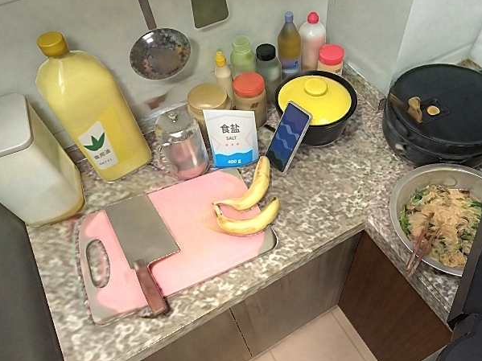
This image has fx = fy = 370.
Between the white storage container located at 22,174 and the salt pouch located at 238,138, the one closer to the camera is the white storage container.
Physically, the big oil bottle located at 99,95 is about 34.9 cm in length.
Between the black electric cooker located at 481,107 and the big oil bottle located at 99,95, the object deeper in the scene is the black electric cooker.
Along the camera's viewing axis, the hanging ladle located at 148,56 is 86.5 cm out.
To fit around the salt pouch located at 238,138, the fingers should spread 11.9 cm.
